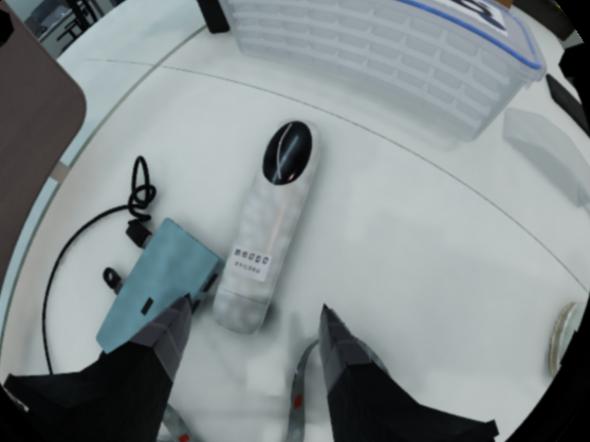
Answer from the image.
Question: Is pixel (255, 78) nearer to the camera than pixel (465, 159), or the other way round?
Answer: pixel (465, 159)

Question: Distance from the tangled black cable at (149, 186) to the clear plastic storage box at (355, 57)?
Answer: around 202mm

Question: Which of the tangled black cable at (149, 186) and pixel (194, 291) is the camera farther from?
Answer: the tangled black cable at (149, 186)

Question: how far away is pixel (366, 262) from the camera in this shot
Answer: around 157mm

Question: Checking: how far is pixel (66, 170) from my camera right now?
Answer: around 211mm

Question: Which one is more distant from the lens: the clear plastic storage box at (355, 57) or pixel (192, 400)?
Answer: the clear plastic storage box at (355, 57)

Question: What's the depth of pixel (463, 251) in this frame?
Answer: around 152mm

